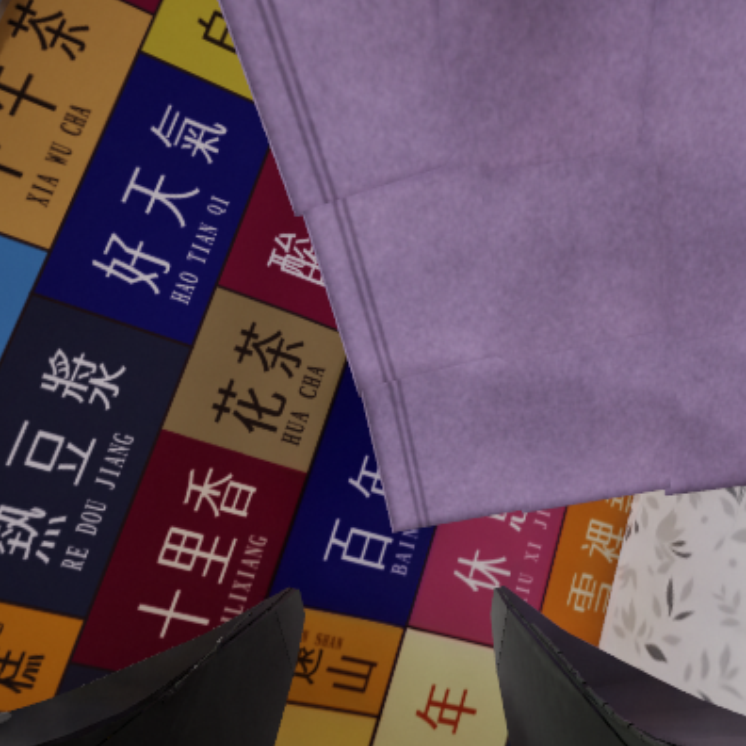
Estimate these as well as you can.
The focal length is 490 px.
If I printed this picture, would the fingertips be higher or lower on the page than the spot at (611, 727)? The fingertips are higher in the picture.
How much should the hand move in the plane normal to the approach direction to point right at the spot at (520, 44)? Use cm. Go 4 centimetres right and 12 centimetres up.
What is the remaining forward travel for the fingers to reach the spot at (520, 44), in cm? About 16 centimetres, forward only.
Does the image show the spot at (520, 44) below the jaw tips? No.
